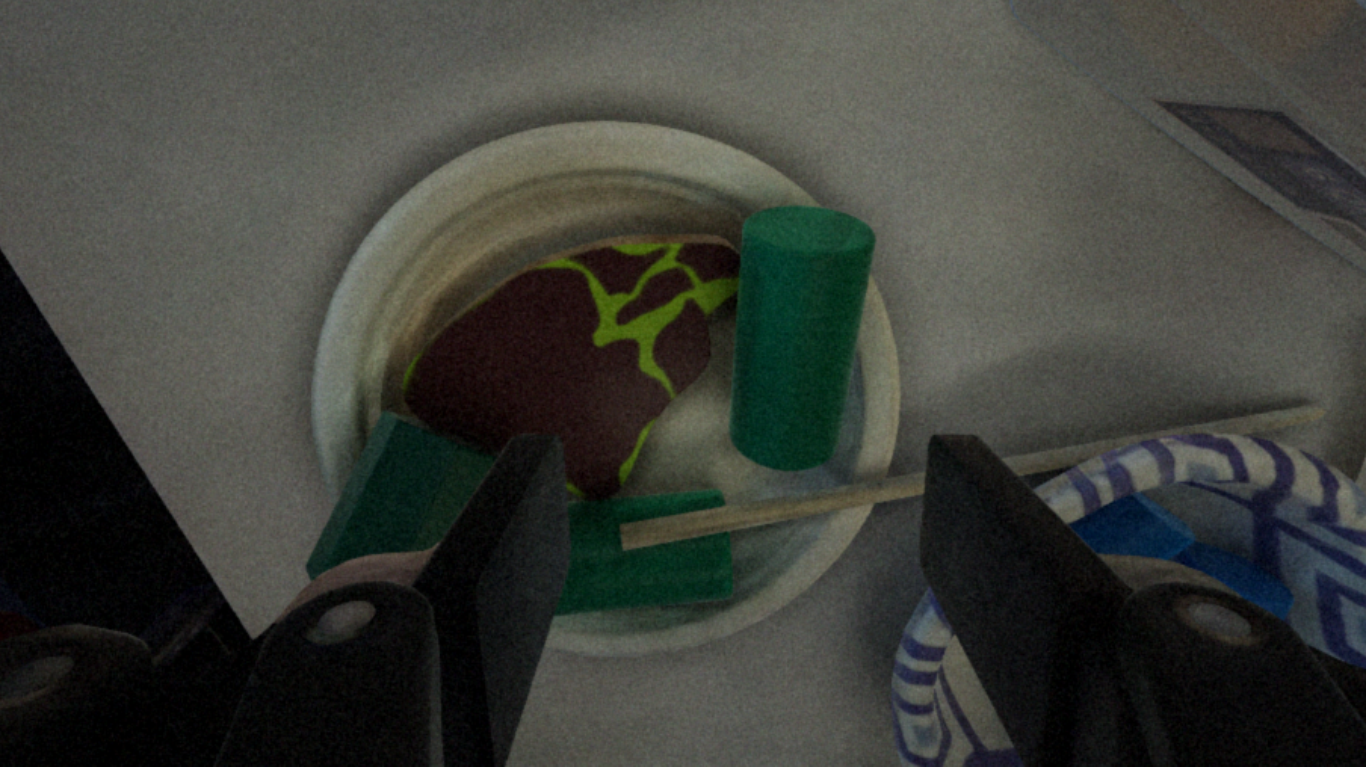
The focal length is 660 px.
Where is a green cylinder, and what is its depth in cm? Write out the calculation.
Pixel: (789, 425)
Endpoints: (766, 467), (814, 207)
Span in the image = √((814 − 766)² + (467 − 207)²) = 264 px
Real span ≈ 6.5 cm
Depth = focal length × real span ÷ span in the image = 660 × 6.5 ÷ 264 = 16.2 cm
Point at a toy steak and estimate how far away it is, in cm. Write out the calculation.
Pixel: (562, 331)
Endpoints: (502, 279), (672, 399)
Span in the image = √((672 − 502)² + (399 − 279)²) = 208 px
Real span ≈ 5.3 cm
Depth = focal length × real span ÷ span in the image = 660 × 5.3 ÷ 208 = 16.8 cm
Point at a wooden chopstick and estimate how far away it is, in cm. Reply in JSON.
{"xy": [813, 506], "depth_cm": 17.4}
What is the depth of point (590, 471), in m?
0.181
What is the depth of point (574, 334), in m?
0.167
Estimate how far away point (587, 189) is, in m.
0.161
